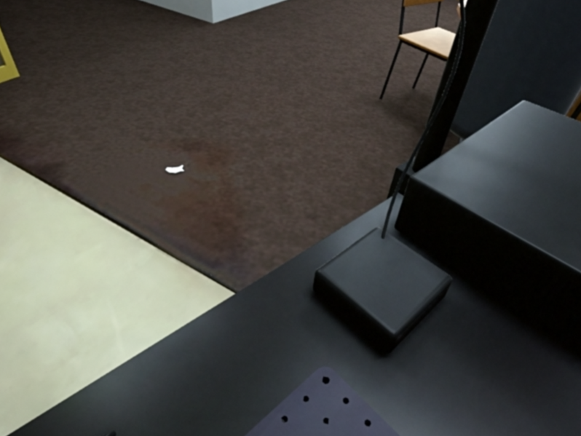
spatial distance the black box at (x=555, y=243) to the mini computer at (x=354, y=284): 214 mm.
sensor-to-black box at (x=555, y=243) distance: 397 mm.
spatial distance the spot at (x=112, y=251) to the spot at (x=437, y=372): 1480 mm.
